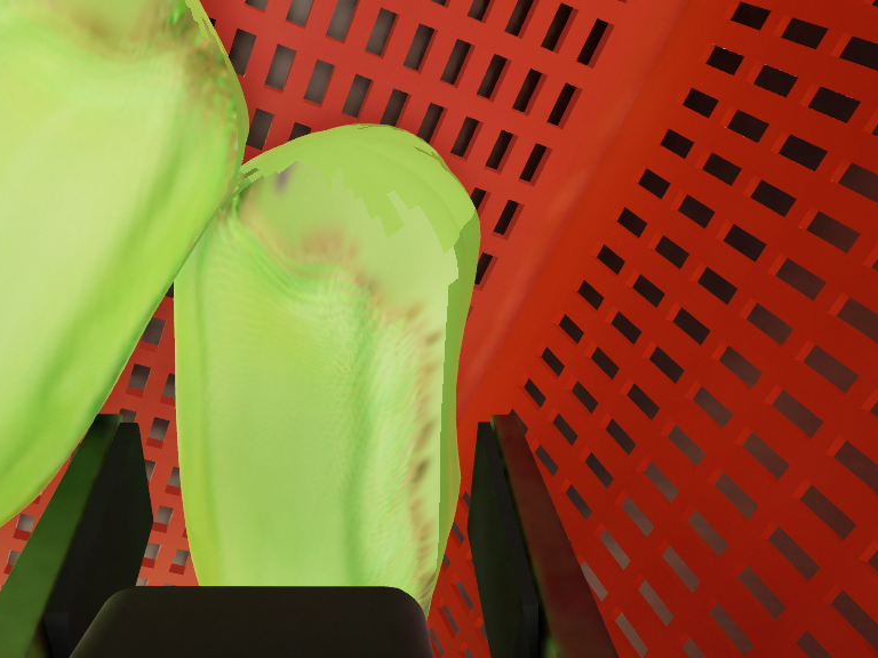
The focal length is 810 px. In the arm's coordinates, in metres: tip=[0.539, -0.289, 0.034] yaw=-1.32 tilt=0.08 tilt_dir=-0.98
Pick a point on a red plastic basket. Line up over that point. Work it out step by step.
Red plastic basket: pixel (584, 152)
Going straight down, the gripper lands at: (301, 367)
Offset right in the picture: about 0.055 m
Offset up in the picture: about 0.045 m
Picture right, in the arm's axes = (cos(yaw), sin(yaw)) = (cos(-1.32), sin(-1.32)) = (0.248, -0.969)
Picture up, in the arm's axes = (-sin(yaw), cos(yaw)) = (0.969, 0.248)
Move = offset right * picture right + offset up * picture up = 0.055 * (0.248, -0.969) + 0.045 * (0.969, 0.248) = (0.057, -0.042) m
Target = tip + move = (0.539, -0.289) + (0.057, -0.042) = (0.596, -0.331) m
Length of the move = sqrt(0.057^2 + (-0.042)^2) = 0.071 m
Lined up already (within 0.02 m)? 0.071 >= 0.02, so no
